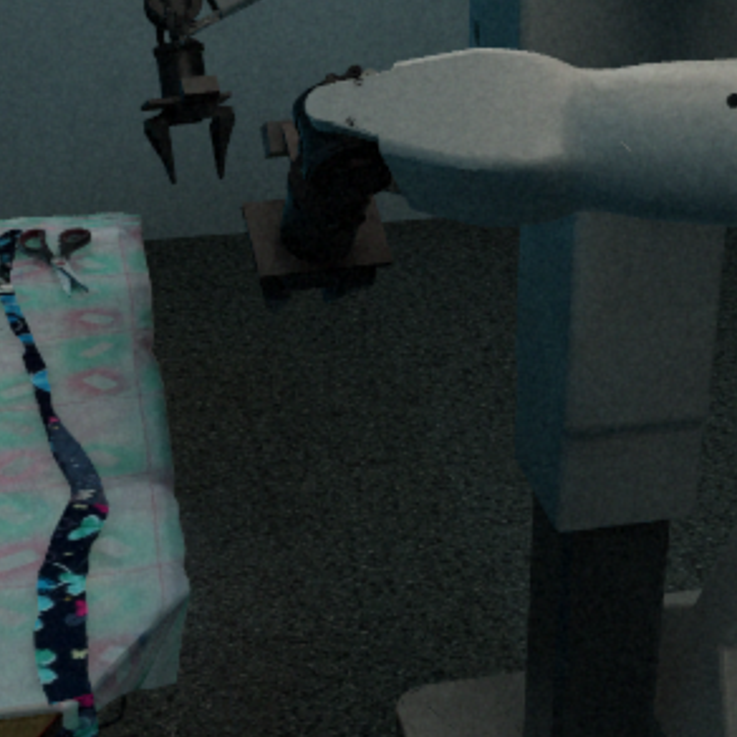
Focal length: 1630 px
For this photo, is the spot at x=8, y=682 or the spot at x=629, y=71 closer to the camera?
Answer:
The spot at x=629, y=71.
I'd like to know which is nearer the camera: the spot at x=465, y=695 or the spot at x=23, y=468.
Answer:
The spot at x=23, y=468.
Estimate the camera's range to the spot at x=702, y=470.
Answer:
3.14 metres.
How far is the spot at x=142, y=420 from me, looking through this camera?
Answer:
1.62 metres.
